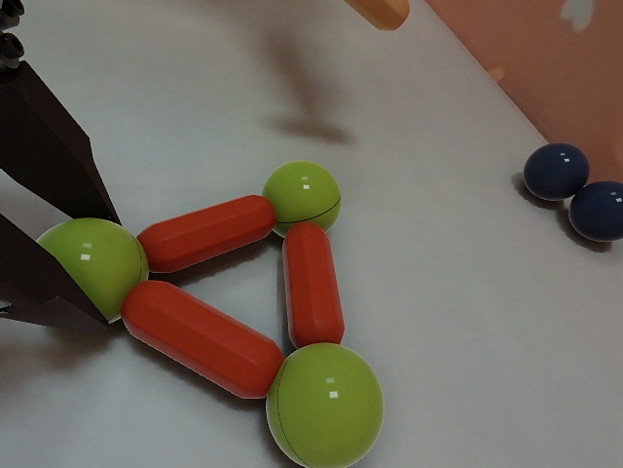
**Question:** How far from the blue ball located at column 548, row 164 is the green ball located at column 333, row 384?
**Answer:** 19.6 cm.

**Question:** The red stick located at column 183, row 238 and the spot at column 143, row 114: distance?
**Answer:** 11.0 cm.

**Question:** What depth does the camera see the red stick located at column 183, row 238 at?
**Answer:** 13.5 cm.

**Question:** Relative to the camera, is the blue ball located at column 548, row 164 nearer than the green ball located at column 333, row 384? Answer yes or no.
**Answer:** No.

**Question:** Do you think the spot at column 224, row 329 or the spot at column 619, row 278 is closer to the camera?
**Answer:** The spot at column 224, row 329.

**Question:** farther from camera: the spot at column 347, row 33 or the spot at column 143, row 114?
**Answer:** The spot at column 347, row 33.

